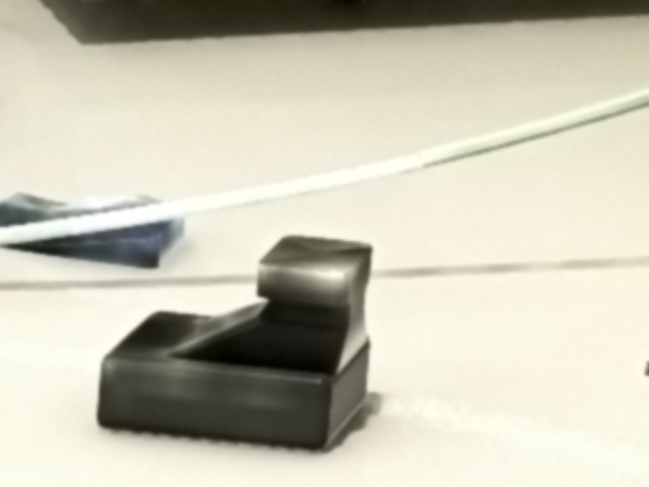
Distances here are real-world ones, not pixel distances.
<question>How much is the distance from point x=58, y=252 to point x=534, y=455?</question>
<answer>30 centimetres</answer>
<question>If I'm looking through this camera, how far away is the black block @ x=283, y=388?</question>
<answer>196 centimetres</answer>
<question>Along the viewing direction, how far away is point x=58, y=252?</question>
<answer>219 centimetres</answer>
<question>I want to know how far point x=73, y=131 is from the camera.</question>
<answer>238 centimetres</answer>
<question>Tell me the distance between the black block @ x=283, y=388 and point x=466, y=106.</question>
<answer>49 centimetres</answer>
<question>Range to point x=77, y=265?</question>
<answer>218 centimetres</answer>
<question>How far off is point x=608, y=304 from whoever took this picture?</question>
<answer>215 centimetres</answer>
<question>how far is point x=608, y=304 from point x=73, y=131 in real life</question>
<answer>33 centimetres</answer>
